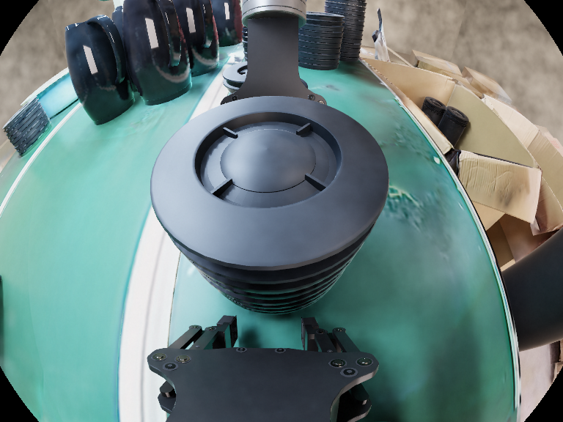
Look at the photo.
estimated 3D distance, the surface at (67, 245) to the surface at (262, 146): 27 centimetres
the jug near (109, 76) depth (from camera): 28 centimetres
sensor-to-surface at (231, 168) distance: 9 centimetres
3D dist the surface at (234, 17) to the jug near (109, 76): 50 centimetres
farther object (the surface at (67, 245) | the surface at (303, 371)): The surface at (67, 245)
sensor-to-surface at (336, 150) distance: 10 centimetres
